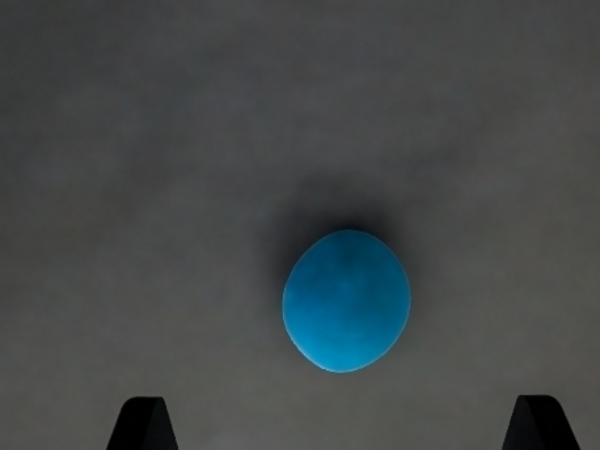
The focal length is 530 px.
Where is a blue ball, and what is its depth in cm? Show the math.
Position in the image: (360, 305)
Endpoints: (298, 348), (393, 253)
Apparent size = √((393 - 298)² + (348 - 253)²) = 134 px
Actual size ≈ 3.3 cm
Depth = focal length × actual size / apparent size = 530 × 3.3 / 134 = 13.1 cm
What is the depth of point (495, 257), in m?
0.146
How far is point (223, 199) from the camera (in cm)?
14.4
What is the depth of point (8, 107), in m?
0.137
